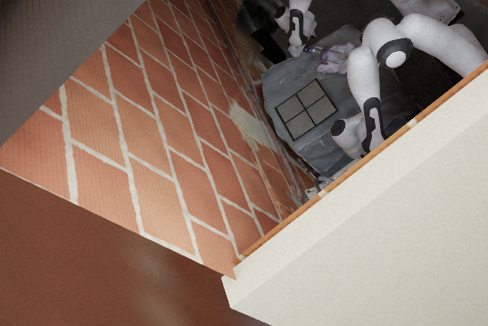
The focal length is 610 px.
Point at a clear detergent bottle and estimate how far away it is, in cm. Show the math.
Pixel: (325, 54)
Edges: (308, 50), (343, 59)
Size in the image = sqrt((343 - 308)^2 + (59 - 50)^2) = 36 px
Physical size ≈ 18.9 cm
Distance from the camera = focal length * physical size / size in the image = 610 * 18.9 / 36 = 320.2 cm
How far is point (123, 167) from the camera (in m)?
1.677
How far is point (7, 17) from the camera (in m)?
1.573
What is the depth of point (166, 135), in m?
2.065
